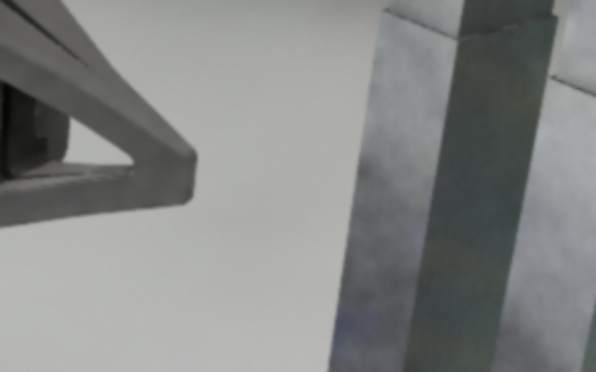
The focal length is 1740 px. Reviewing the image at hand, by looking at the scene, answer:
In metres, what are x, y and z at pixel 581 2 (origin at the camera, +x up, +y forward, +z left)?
(0.075, 0.708, -0.116)

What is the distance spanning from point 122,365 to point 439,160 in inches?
61.17

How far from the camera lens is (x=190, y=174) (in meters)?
0.44

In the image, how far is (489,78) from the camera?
30.81 inches

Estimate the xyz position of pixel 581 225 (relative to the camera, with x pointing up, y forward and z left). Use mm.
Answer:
(-17, 729, -119)

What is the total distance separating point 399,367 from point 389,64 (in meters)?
0.15

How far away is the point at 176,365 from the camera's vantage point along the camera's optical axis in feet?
7.54

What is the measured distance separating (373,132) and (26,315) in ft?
5.38

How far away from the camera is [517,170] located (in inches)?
32.64

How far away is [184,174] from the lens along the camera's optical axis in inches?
17.28

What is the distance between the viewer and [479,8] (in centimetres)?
76.1

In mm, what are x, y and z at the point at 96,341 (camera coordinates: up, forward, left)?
(-208, 2333, 269)

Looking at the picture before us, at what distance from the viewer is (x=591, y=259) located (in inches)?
28.69

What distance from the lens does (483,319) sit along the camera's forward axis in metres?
0.86

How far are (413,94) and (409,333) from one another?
11.5 cm

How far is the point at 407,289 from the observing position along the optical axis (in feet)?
2.65

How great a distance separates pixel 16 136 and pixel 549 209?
12.71 inches
